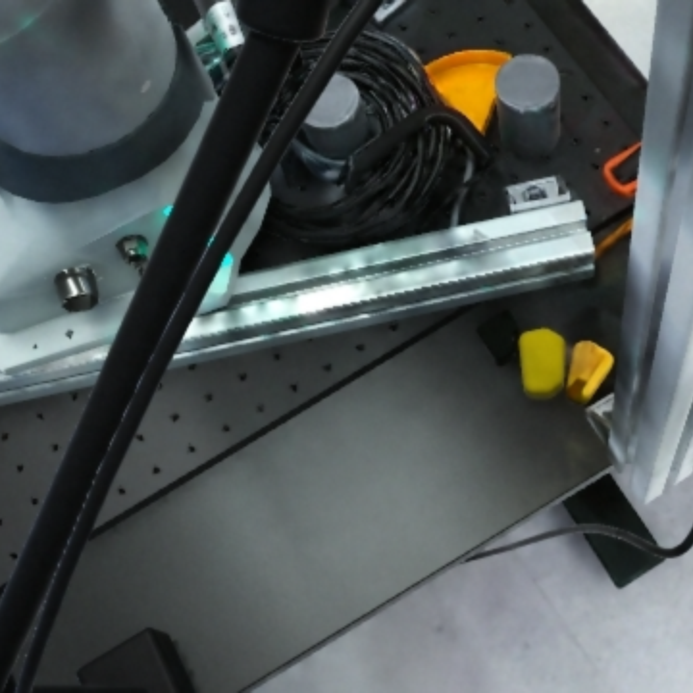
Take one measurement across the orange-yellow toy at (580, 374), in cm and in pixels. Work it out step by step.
Physical span ≈ 4.0 cm
Edge pixels: (566, 397), (600, 346)
Span in pixels = √((600 - 566)² + (397 - 346)²) = 61 px
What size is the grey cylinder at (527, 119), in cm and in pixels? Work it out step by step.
Physical span ≈ 7.3 cm
Edge pixels: (527, 53), (527, 159)
Span in pixels = 159 - 53 = 106 px
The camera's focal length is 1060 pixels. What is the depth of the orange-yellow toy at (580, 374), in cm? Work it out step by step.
Depth = focal length × physical span / span in pixels = 1060 × 4.0 / 61 = 69.5 cm
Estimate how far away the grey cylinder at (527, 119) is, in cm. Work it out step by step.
Depth = focal length × physical span / span in pixels = 1060 × 7.3 / 106 = 73.0 cm
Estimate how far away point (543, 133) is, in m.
0.709
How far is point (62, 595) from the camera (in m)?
0.258
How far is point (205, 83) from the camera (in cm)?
58.9
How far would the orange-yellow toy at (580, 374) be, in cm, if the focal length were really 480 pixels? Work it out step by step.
Depth = focal length × physical span / span in pixels = 480 × 4.0 / 61 = 31.5 cm
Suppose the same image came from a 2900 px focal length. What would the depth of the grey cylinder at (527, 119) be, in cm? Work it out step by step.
Depth = focal length × physical span / span in pixels = 2900 × 7.3 / 106 = 199.7 cm
